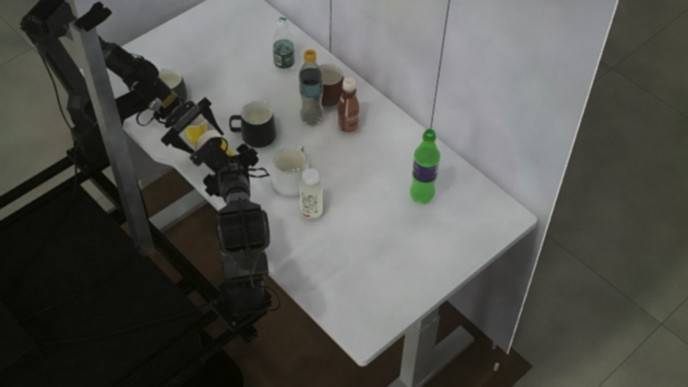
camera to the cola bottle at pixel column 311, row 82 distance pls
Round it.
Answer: Roughly 2.4 m from the viewpoint.
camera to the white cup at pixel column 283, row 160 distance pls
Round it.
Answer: Roughly 2.4 m from the viewpoint.
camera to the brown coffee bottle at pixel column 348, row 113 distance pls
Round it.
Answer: Roughly 2.4 m from the viewpoint.
